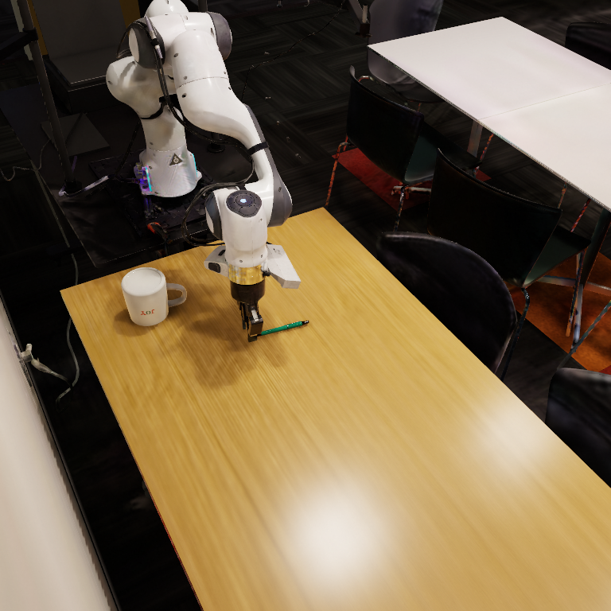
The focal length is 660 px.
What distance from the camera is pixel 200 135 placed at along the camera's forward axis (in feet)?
4.59

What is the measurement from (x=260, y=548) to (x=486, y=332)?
2.830ft

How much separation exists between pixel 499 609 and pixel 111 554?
4.167 ft

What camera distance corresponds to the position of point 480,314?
5.622ft

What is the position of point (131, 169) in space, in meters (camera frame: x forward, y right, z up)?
(2.069, -0.547, 0.429)

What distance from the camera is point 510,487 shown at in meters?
1.24

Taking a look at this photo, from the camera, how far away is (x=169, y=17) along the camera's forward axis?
4.491 feet

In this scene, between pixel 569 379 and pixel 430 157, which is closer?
pixel 569 379

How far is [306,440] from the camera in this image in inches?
51.34

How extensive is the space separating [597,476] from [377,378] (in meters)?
0.47

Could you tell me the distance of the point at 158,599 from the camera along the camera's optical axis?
1.85m

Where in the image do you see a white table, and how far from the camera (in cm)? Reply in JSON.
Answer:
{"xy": [528, 65], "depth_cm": 274.4}

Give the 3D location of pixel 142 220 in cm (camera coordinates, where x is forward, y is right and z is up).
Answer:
(186.9, -46.4, 24.1)

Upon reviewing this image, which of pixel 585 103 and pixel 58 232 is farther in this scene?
pixel 58 232

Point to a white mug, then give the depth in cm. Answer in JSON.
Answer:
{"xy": [150, 284], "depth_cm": 147.8}

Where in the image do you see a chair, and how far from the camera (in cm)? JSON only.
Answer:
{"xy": [475, 204], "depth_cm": 205.1}

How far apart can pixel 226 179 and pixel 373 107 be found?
0.74 meters

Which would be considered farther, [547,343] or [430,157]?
[430,157]

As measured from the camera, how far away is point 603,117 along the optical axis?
2.42 metres

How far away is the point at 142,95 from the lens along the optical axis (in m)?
1.68
